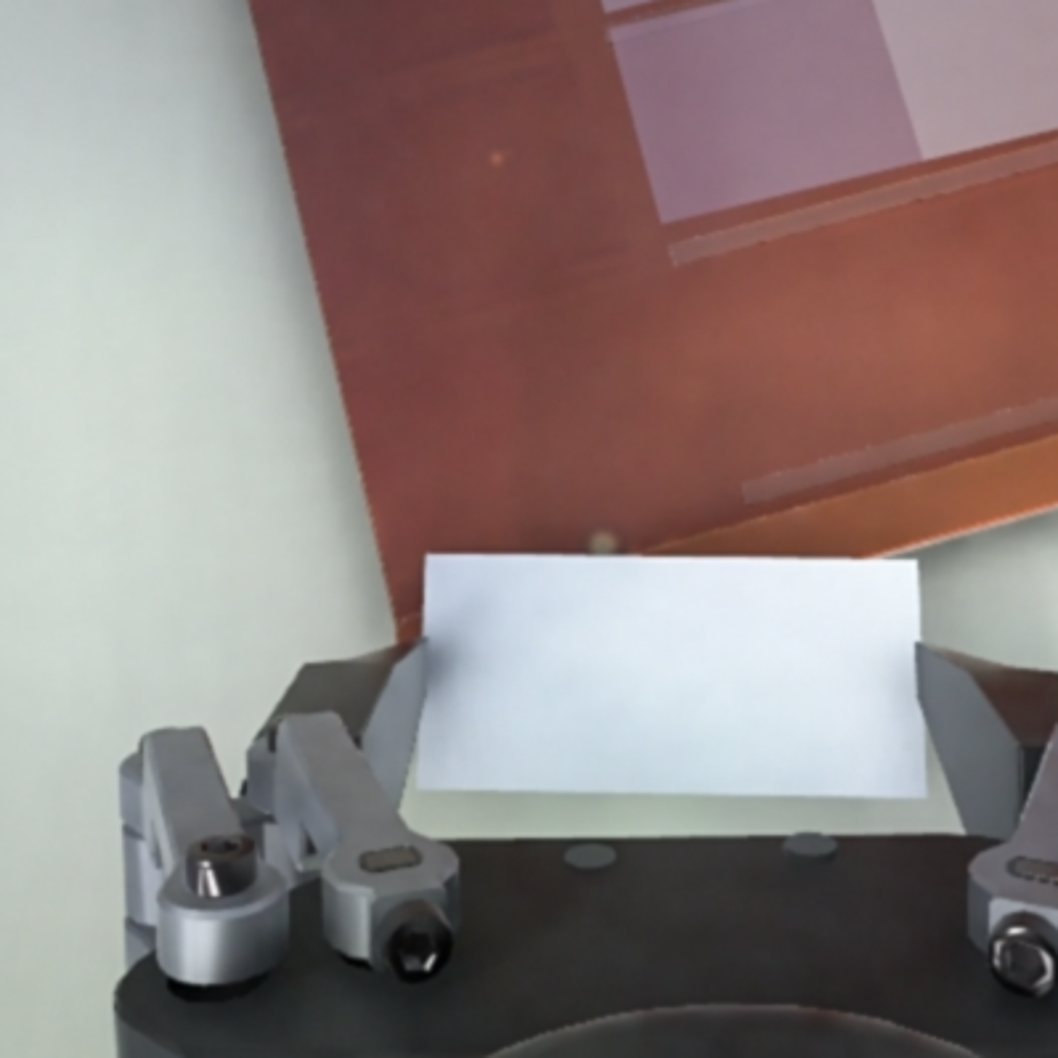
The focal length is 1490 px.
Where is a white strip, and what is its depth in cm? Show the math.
Pixel: (513, 629)
Edges: (427, 670), (914, 679)
Size in the image = sqrt((914 - 427)**2 + (679 - 670)**2) = 487 px
True size ~ 7.3 cm
Depth = focal length * true size / size in the image = 1490 * 7.3 / 487 = 22.3 cm
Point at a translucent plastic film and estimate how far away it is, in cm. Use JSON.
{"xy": [852, 70], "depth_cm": 27.8}
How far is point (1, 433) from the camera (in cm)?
28.2
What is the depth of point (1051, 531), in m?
0.272
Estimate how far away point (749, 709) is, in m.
0.224
